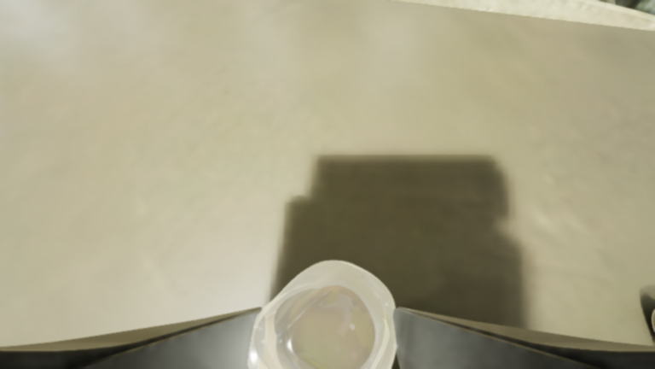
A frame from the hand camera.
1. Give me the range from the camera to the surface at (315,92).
The depth is 6.8 in.
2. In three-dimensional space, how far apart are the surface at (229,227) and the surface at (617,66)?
Somewhere around 11.0 in.
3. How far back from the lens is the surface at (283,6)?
Around 8.4 in.
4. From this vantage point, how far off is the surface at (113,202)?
Around 5.5 in.
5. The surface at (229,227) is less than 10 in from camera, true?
yep
